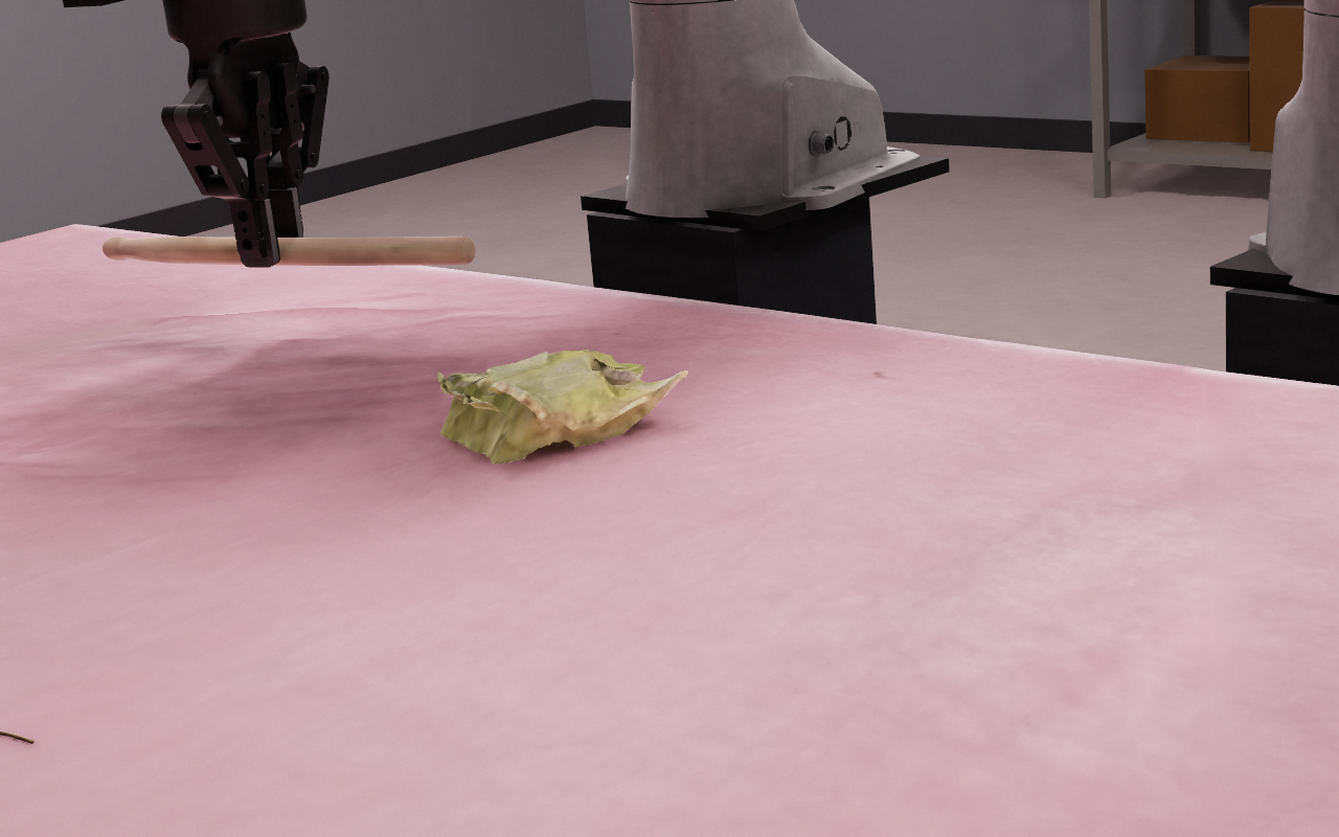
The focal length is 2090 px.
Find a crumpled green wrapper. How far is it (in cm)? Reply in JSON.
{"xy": [588, 396], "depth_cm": 95.1}
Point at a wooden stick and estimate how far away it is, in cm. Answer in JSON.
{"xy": [377, 247], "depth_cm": 113.8}
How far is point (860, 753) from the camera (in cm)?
63.7
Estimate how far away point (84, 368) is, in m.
1.164
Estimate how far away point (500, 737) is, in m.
0.669
